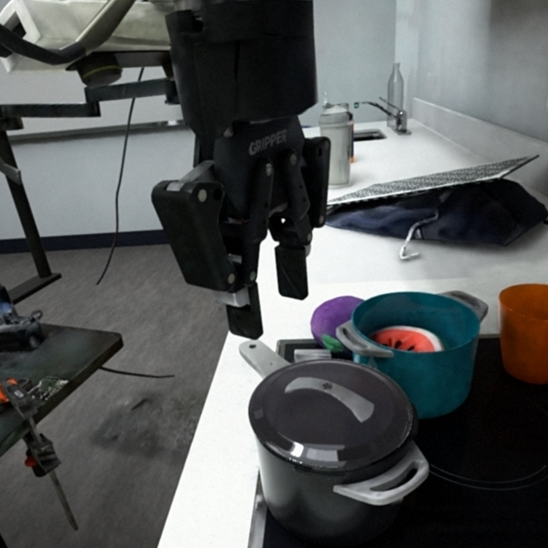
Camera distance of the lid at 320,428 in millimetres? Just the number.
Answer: 289
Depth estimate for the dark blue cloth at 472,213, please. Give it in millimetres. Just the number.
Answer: 750
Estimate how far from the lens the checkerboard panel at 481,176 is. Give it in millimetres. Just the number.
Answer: 809
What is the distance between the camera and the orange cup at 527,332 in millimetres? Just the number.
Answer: 420
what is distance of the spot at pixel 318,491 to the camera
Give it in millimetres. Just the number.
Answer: 277
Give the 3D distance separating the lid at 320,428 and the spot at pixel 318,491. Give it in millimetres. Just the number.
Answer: 38
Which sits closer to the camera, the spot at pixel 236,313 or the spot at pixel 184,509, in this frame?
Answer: spot at pixel 236,313
